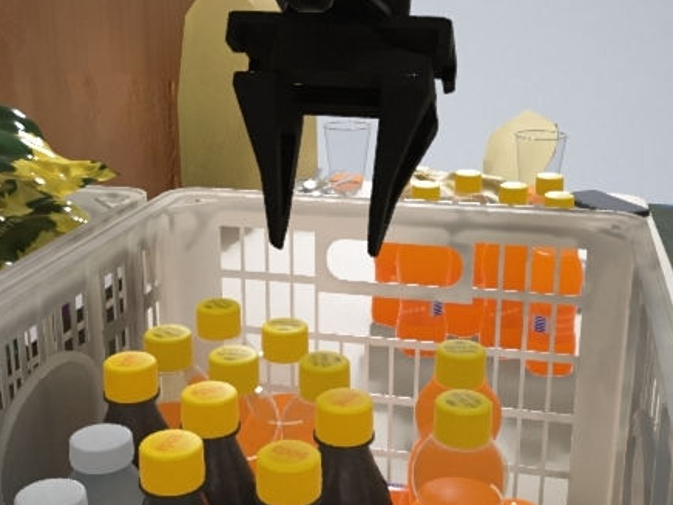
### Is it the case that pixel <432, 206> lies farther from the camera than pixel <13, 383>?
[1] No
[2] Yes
[2]

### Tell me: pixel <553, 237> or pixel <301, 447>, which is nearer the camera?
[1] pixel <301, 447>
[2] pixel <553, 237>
[1]

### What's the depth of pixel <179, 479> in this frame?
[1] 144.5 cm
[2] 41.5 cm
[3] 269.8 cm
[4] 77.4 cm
[2]

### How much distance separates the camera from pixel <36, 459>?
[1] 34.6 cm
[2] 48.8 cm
[2]

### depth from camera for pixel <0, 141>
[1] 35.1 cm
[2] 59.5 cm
[2]

